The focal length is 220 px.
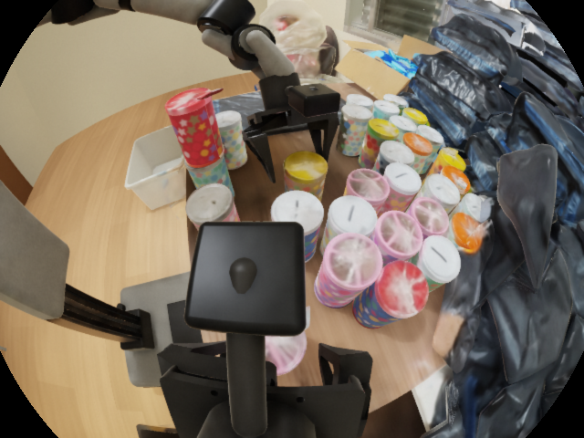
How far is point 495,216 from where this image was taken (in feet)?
0.719

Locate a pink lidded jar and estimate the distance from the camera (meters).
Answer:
(324, 285), 0.237 meters

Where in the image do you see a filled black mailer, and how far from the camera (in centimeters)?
(496, 130), 26.7 centimeters

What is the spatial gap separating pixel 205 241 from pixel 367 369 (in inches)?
4.52

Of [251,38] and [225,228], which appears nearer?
[225,228]

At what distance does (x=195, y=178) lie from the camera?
0.304 m

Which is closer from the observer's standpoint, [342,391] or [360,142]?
[342,391]

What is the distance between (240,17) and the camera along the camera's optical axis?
0.624 feet

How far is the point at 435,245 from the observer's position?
0.227m

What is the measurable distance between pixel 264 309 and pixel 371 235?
0.706ft

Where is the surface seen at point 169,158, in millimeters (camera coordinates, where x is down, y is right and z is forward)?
(-488, -986, 1540)

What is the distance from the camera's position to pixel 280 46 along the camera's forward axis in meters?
0.912

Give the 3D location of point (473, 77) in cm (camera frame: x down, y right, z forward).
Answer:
(-29.1, 37.2, 27.5)

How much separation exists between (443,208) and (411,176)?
0.227 ft

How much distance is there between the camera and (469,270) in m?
0.220

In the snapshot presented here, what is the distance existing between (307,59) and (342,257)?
3.788 feet

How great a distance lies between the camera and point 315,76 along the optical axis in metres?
1.090

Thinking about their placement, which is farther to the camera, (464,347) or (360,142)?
(360,142)

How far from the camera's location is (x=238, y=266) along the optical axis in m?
0.070
